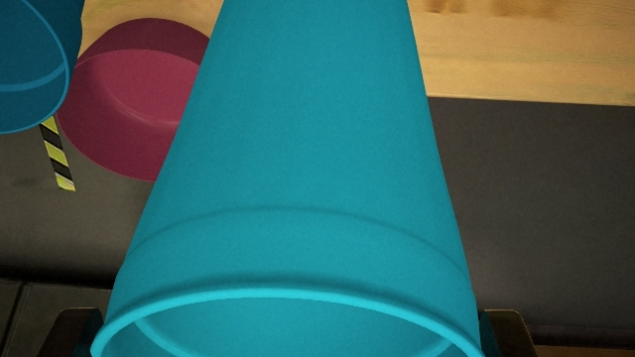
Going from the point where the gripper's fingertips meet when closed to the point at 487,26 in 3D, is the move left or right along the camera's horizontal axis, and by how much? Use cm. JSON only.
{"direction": "right", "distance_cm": 11.6}

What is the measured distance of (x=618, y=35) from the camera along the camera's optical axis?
441mm

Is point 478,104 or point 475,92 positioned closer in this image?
point 475,92

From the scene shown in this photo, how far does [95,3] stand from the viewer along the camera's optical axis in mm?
419

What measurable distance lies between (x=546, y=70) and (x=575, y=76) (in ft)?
0.075

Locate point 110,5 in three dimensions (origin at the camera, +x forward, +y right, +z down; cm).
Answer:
(42.0, -13.0, -10.9)

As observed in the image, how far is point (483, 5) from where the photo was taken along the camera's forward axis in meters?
0.423

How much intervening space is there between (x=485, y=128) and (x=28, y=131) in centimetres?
131.3

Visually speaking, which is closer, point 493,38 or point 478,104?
point 493,38

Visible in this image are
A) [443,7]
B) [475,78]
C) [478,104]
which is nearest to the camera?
[443,7]

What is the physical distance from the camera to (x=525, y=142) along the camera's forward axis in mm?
1951

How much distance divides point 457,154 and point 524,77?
60.90 inches

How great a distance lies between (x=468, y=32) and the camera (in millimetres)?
439

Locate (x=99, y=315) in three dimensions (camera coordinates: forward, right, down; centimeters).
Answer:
(12.4, -4.0, 2.5)

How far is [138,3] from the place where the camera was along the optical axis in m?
0.420

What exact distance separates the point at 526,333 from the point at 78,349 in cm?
7.7

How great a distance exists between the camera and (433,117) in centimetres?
187.9

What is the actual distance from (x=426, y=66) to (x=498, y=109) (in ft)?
4.799

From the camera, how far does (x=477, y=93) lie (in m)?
0.479

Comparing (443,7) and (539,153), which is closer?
(443,7)

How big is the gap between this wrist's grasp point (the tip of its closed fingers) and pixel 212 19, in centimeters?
32.7

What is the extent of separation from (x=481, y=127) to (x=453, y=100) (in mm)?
139

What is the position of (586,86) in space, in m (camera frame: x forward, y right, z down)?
(0.475, 0.191, -0.065)

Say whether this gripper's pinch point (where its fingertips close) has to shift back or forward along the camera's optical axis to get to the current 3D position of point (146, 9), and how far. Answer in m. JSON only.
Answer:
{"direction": "forward", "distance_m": 0.288}

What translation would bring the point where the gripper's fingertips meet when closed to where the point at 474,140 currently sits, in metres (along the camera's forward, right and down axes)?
(1.811, 0.462, -0.139)

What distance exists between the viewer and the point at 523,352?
0.365 ft

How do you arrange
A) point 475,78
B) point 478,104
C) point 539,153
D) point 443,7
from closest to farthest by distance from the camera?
point 443,7
point 475,78
point 478,104
point 539,153
